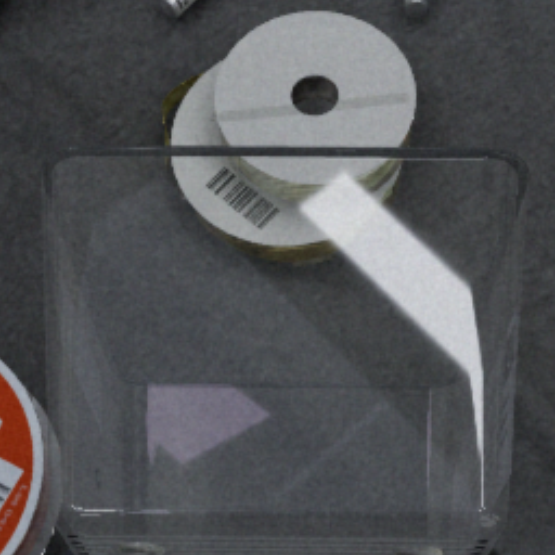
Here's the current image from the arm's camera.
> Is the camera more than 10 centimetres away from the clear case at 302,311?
yes
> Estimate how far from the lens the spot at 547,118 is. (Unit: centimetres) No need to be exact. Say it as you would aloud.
forty-four centimetres
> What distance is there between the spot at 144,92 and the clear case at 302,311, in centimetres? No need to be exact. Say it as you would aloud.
thirty centimetres
